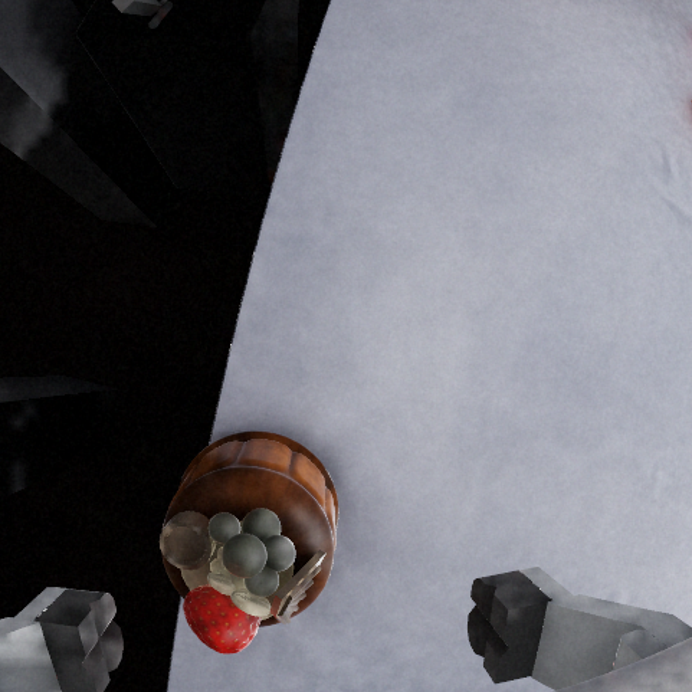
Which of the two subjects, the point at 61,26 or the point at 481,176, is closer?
the point at 481,176

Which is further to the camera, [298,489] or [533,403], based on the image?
[533,403]

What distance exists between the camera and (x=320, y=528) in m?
0.114

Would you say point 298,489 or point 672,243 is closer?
point 298,489

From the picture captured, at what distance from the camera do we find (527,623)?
65 mm

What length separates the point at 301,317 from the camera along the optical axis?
0.162 m

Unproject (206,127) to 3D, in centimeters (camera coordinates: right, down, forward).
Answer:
(-20.3, -34.5, 61.4)

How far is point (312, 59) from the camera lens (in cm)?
17.0

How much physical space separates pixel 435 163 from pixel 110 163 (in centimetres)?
62.8

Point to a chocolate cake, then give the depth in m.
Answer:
(232, 524), 0.096 m

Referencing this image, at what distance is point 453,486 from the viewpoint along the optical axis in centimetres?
16.5

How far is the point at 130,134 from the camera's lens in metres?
0.638

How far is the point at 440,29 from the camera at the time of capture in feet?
0.585

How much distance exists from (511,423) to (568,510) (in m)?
0.051

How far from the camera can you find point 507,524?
6.58 inches

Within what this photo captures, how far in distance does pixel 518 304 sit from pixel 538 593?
125 millimetres

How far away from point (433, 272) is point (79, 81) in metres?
0.566

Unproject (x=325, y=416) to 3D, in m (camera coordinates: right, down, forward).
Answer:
(-0.007, 0.026, 0.161)
